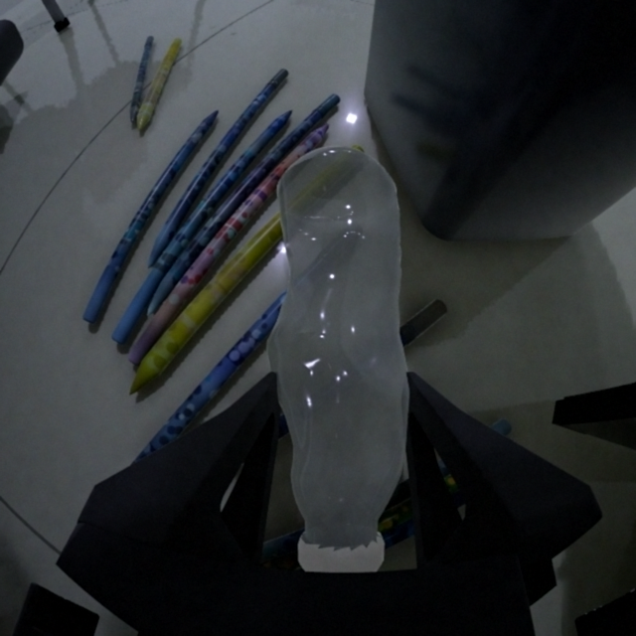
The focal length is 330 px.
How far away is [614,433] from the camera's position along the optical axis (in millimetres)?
111

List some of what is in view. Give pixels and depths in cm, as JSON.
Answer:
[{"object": "clear bottle", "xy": [356, 475], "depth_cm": 9.0}]

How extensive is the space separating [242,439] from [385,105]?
0.187m

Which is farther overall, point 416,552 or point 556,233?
point 556,233

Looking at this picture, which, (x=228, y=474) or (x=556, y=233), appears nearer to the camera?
(x=228, y=474)

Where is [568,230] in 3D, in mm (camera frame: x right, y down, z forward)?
(161, -56, 161)

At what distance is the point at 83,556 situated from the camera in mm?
31

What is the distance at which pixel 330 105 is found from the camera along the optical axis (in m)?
0.186

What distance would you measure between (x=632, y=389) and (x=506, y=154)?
0.109 meters

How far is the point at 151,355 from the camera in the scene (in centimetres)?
12.6

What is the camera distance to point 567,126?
0.076 meters

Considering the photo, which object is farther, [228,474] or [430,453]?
[430,453]

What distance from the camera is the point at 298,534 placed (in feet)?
0.363

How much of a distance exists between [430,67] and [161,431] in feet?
0.618

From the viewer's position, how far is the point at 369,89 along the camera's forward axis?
183 millimetres

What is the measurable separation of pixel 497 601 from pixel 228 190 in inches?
7.28

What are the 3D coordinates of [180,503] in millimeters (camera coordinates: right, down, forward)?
(-22, 29, 43)

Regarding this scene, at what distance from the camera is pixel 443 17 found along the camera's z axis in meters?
0.079
